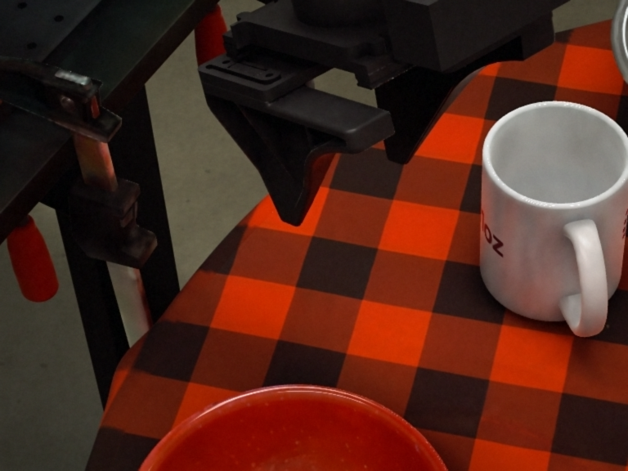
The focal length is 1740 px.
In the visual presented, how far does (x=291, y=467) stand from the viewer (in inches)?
35.96

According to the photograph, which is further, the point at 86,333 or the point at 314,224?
the point at 86,333

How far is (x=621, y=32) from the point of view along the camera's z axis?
40.89 inches

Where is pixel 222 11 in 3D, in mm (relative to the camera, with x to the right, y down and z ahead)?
(-121, -299, 2323)

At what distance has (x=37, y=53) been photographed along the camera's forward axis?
3.124 ft

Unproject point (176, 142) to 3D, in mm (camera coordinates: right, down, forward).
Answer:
(-171, -115, 2158)

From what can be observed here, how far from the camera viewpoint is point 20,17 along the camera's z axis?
0.973 m

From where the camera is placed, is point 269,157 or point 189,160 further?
point 189,160

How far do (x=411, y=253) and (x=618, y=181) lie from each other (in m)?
0.152

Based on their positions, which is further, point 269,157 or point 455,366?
point 455,366

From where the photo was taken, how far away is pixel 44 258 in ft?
3.362

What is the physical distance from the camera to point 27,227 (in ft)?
3.298

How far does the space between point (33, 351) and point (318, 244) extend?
0.967 meters

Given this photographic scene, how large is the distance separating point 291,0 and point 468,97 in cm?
43.3

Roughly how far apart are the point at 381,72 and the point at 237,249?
39.0 cm

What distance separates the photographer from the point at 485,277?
100.0 cm

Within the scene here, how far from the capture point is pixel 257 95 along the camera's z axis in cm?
69.0

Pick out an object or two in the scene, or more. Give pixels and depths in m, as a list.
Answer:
- white mug (558, 179): 1.012 m
